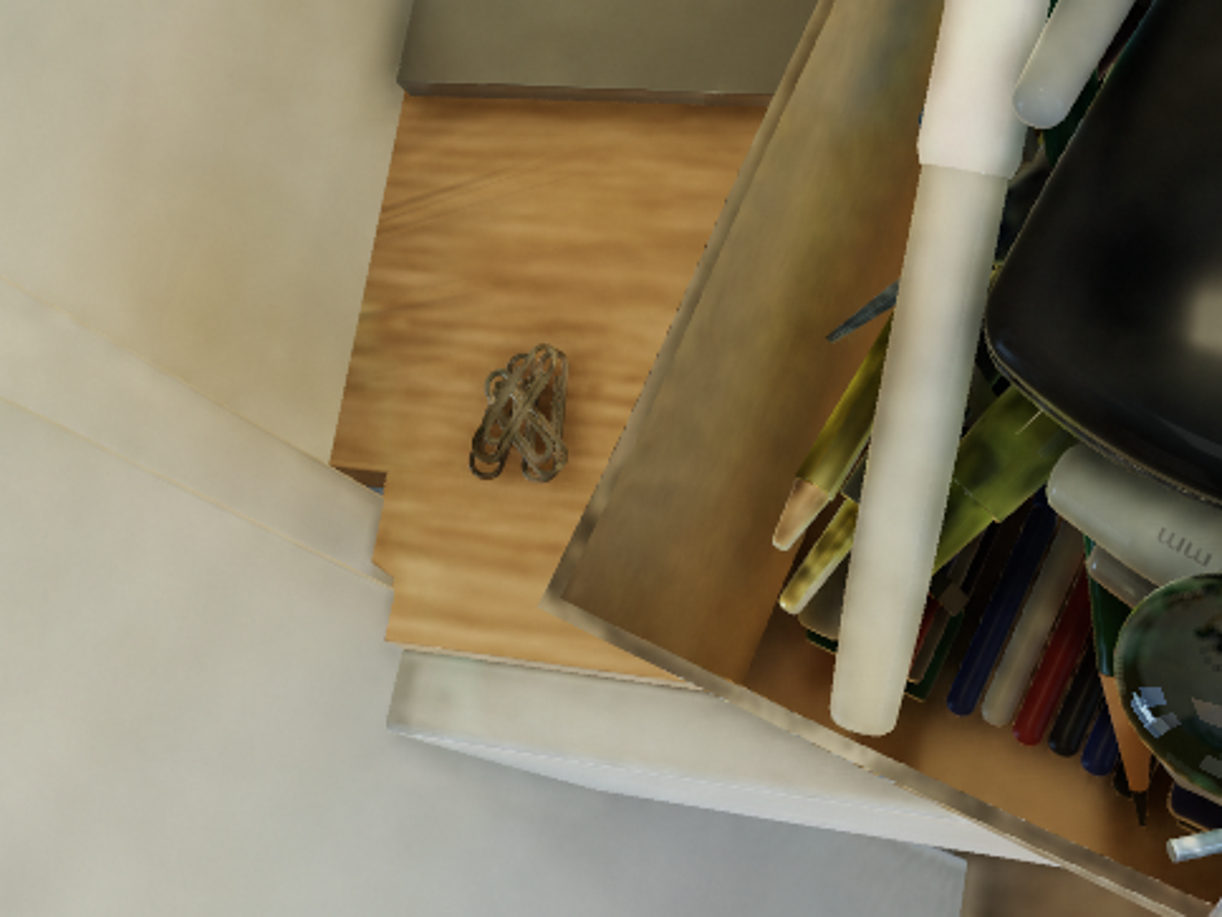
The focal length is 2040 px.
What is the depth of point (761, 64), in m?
0.437
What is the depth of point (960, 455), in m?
0.337
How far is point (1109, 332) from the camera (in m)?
0.309
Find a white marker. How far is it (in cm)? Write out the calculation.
Position in the image: (925, 370)
Opposite edges: (859, 732), (965, 169)
Apparent size = sqrt((965 - 859)**2 + (732 - 169)**2) = 573 px
True size ~ 9.1 cm
Distance from the camera = focal length * true size / apparent size = 2040 * 9.1 / 573 = 32.4 cm
